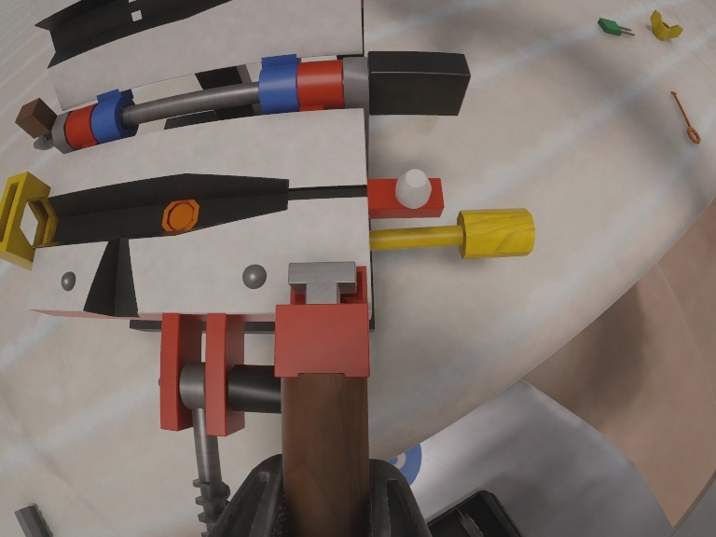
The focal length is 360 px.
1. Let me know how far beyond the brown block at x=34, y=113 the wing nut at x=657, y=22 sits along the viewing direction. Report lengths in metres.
0.161 metres
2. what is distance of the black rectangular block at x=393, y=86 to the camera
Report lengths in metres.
0.105 metres
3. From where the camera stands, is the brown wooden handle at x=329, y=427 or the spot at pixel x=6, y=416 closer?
the brown wooden handle at x=329, y=427
